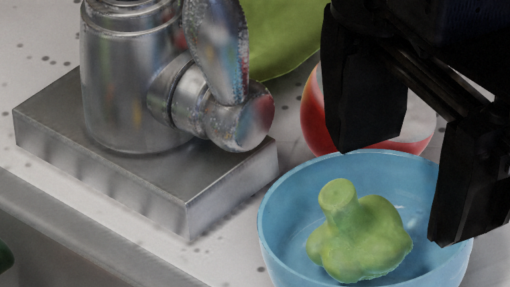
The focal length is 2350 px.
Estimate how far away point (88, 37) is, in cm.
84.1
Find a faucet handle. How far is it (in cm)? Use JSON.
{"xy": [240, 102], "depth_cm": 82.9}
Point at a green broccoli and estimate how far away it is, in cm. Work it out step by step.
Pixel: (368, 232)
Opposite edges: (336, 280), (378, 195)
Size in pixels = √((378 - 336)² + (280 - 195)²) = 95 px
True size ≈ 3.3 cm
Depth = focal length × true size / size in pixels = 2350 × 3.3 / 95 = 81.6 cm
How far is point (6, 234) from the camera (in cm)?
87.4
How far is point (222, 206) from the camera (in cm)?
85.9
